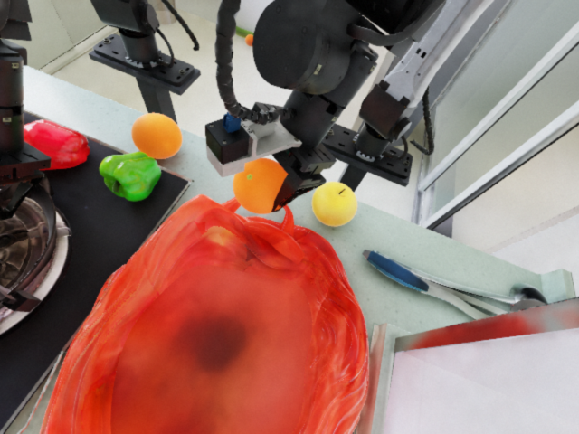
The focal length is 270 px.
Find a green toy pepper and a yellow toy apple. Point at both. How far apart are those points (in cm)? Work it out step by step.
Green toy pepper: at (142, 172), depth ≈ 40.3 cm
Yellow toy apple: at (340, 205), depth ≈ 44.5 cm
Difference across the image ≈ 30.0 cm
Depth difference = 44.5 - 40.3 = 4.2 cm
Total distance = √(difference across the image² + depth difference²) = √(30.0² + 4.2²) = 30.3 cm
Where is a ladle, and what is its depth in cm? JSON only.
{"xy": [523, 294], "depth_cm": 48.7}
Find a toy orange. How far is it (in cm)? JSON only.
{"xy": [146, 131], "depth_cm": 44.2}
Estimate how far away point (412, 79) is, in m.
0.420
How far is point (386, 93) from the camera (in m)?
0.447
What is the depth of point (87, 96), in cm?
53.9
